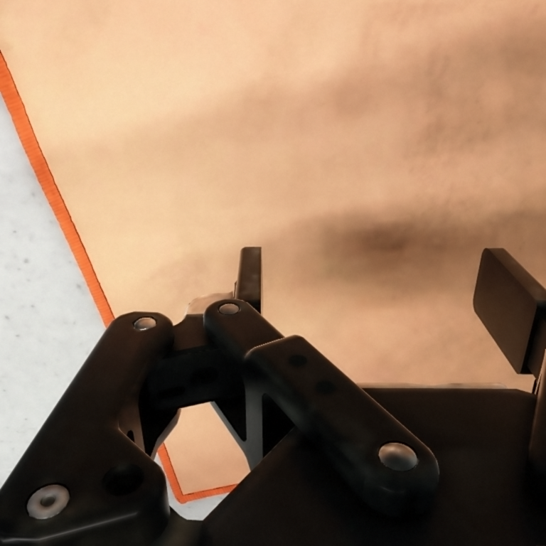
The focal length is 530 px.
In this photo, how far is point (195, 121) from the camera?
190 mm

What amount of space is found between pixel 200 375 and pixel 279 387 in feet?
0.11

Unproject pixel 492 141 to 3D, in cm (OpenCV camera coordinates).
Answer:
(8.2, -4.9, 19.7)

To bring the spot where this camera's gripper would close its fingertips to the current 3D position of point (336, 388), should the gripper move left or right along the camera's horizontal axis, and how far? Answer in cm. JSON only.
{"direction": "left", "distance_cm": 2.0}

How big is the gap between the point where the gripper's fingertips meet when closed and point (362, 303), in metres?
0.06

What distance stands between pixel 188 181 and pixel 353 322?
0.10 metres

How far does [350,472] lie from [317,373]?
2.0 cm

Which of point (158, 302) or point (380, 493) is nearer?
point (380, 493)

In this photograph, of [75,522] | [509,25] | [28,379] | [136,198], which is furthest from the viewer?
[28,379]

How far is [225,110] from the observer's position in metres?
0.19

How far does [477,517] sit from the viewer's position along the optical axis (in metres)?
0.07

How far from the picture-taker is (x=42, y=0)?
169 millimetres

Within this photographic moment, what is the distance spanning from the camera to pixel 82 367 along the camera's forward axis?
0.335 ft

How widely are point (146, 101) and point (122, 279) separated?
2.93 inches

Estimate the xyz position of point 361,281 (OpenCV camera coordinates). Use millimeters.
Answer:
(38, 4, 225)

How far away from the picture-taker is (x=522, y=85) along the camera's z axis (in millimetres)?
186

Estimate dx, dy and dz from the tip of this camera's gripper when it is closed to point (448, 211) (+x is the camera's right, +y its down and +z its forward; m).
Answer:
(0.039, -0.023, 0.035)

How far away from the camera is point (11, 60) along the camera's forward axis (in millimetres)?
178

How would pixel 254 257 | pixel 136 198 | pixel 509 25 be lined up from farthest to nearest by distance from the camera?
pixel 136 198 > pixel 509 25 > pixel 254 257

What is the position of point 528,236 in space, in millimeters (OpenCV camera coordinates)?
(105, -15, 216)

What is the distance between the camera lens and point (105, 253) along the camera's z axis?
21.5 centimetres

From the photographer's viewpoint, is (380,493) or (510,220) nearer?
(380,493)

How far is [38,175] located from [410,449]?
17.1 centimetres

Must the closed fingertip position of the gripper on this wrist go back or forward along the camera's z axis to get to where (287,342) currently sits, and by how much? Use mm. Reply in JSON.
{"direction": "back", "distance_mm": 72}

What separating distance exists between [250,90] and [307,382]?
125mm

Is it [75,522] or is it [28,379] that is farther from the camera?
[28,379]

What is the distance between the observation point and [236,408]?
0.12 m
